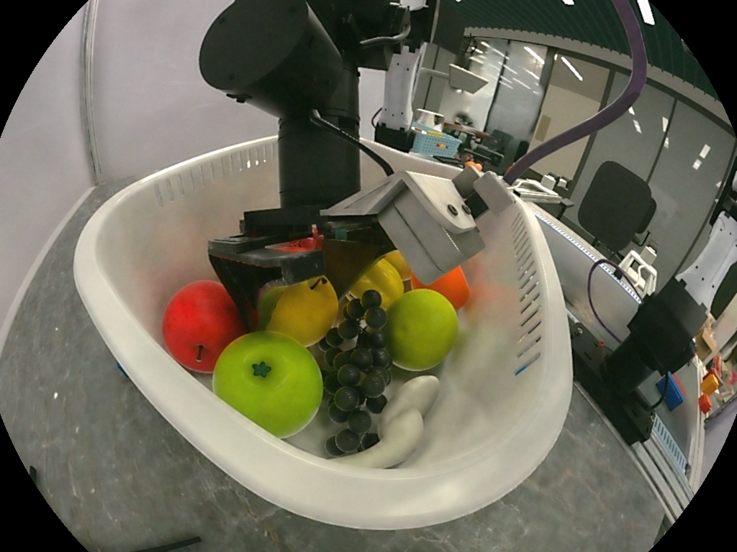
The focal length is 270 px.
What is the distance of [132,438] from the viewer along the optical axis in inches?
5.21

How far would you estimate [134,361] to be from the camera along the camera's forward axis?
6.2 cm

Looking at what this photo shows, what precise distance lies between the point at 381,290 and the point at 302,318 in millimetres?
94

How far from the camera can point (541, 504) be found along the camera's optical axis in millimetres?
143

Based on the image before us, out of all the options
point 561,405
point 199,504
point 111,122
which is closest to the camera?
point 561,405

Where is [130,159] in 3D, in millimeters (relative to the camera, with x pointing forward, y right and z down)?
(507, -674, -331)

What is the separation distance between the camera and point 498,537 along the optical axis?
124 mm

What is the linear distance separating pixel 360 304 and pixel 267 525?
184 millimetres

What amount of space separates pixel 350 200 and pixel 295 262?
0.125 ft

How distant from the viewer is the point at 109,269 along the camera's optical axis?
4.04 inches

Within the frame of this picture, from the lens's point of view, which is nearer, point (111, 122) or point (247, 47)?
point (247, 47)

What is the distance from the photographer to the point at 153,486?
0.112 m

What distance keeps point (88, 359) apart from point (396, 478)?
0.317 meters

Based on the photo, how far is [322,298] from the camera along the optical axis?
0.210 meters

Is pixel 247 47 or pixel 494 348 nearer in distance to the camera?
pixel 247 47

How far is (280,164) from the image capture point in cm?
16.0

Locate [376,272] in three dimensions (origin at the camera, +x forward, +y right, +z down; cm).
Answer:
(26.3, 0.8, -0.3)
